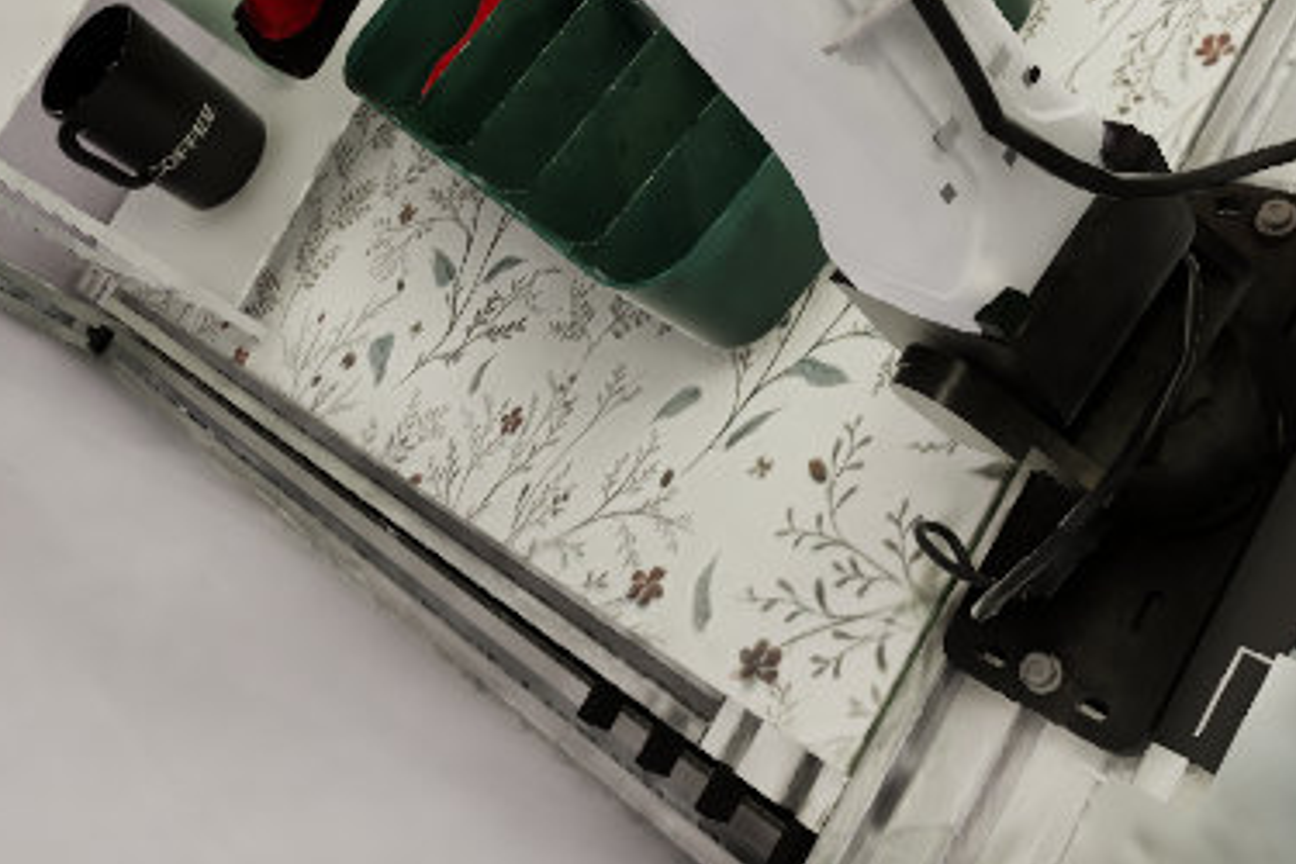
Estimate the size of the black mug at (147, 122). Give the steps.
Real size ≈ 13.5 cm
Edge pixels: (62, 52), (234, 194)
Apparent size = √((234 - 62)² + (194 - 52)²) = 223 px
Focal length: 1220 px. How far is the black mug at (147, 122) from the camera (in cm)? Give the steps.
Depth = focal length × real size / apparent size = 1220 × 13.5 / 223 = 73.9 cm
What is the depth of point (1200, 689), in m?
0.380
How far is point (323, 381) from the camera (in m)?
0.701
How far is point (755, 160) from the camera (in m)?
0.555
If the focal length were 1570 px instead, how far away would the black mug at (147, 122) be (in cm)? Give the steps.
Depth = focal length × real size / apparent size = 1570 × 13.5 / 223 = 95.0 cm
